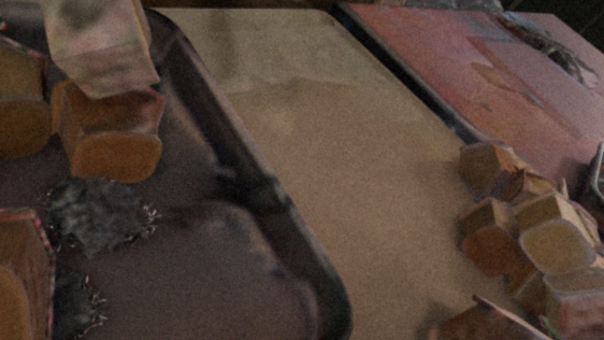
Checking the surface at 18,128 against the surface at 270,203, the one with less depth is the surface at 18,128.
The distance between the camera and the surface at 99,311 comes out to 0.205 m.
Relative to the camera, the surface at 565,255 sits at a depth of 0.371 m.
